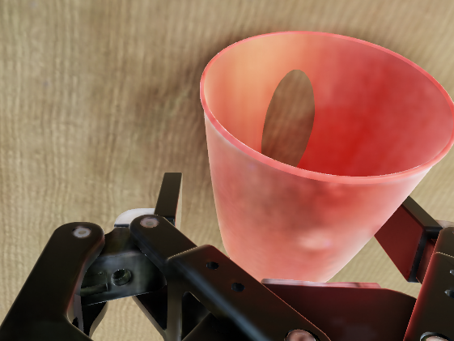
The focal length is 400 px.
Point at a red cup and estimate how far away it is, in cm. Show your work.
Location: (366, 161)
Opposite edges: (319, 32), (350, 260)
Apparent size = sqrt((350 - 319)**2 + (260 - 32)**2) = 230 px
True size ~ 8.6 cm
Distance = focal length * true size / apparent size = 400 * 8.6 / 230 = 15.0 cm
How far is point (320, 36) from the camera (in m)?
0.154
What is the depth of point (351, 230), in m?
0.121
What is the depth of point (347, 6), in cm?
15.0
